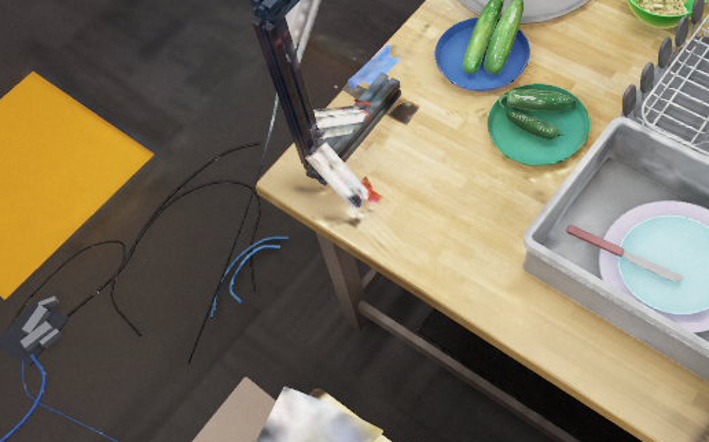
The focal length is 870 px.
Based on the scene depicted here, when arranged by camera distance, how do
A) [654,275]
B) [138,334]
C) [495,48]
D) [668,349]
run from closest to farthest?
1. [668,349]
2. [654,275]
3. [495,48]
4. [138,334]

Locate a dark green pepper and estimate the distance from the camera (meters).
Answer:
[554,105], 1.580 meters

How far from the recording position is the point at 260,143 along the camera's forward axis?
8.416ft

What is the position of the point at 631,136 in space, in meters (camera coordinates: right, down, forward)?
(0.465, -0.142, 1.451)

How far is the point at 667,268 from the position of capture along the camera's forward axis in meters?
1.41

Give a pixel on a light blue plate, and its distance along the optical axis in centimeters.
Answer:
[693, 257], 141.3 centimeters

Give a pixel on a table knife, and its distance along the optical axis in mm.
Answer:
[573, 232], 1428 mm

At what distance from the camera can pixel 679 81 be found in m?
1.58

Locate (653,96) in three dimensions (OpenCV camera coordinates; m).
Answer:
(0.543, -0.226, 1.569)

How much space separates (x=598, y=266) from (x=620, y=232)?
0.234 feet

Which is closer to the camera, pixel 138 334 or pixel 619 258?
pixel 619 258

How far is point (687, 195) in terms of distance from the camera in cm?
146.7

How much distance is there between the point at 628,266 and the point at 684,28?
17.60 inches

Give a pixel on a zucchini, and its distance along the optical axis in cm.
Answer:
(487, 19), 167.8 cm

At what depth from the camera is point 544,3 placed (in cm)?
174.7

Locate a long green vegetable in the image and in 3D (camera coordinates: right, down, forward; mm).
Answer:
[502,52], at (280, -319, 1642)

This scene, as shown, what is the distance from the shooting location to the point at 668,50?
1.50 m

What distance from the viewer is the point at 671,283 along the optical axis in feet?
4.58

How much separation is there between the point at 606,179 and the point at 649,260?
17.3cm

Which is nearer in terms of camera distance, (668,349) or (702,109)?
(668,349)

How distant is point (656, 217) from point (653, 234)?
28mm

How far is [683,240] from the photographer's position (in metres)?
1.43
